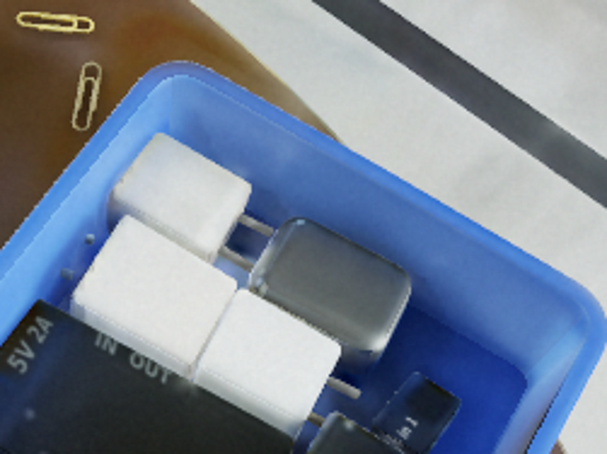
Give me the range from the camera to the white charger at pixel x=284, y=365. 731 mm
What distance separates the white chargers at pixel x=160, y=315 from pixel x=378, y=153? 1040 mm
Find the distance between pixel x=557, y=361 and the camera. 757 mm
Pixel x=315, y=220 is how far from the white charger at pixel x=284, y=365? 78 mm
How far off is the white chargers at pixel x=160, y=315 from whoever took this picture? 733 mm
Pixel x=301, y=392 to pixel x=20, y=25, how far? 218 mm
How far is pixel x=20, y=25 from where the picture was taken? 837 mm
